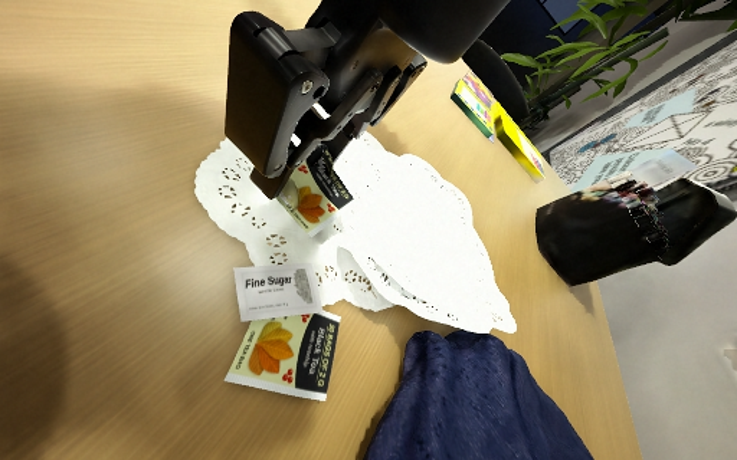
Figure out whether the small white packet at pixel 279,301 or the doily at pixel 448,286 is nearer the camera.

The small white packet

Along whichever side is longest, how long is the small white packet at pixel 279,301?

55mm

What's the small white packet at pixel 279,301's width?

38mm

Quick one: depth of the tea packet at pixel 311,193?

194mm

